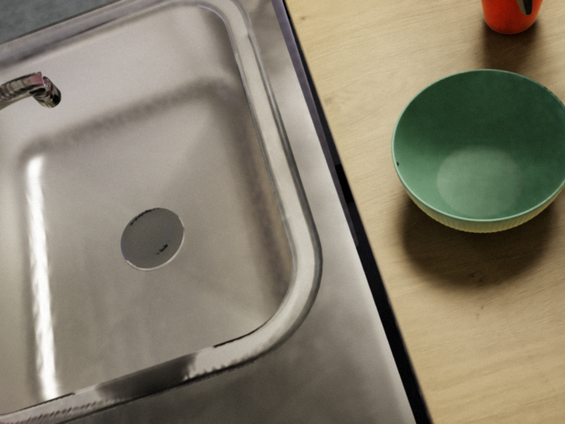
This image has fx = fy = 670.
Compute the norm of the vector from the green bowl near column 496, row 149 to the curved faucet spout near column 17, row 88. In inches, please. Just about 17.6 inches.
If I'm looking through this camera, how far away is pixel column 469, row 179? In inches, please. The depth is 23.8 inches.
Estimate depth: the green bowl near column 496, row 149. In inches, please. That's 24.0 inches.
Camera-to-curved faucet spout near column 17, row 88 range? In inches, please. I'd estimate 24.8 inches.
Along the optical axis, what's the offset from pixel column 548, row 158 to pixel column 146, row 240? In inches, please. 10.9 inches more distance.
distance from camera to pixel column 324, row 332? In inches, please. Depth: 23.0 inches.
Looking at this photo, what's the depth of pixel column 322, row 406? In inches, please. I'd estimate 21.9 inches.
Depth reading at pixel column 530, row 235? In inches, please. Roughly 22.5 inches.
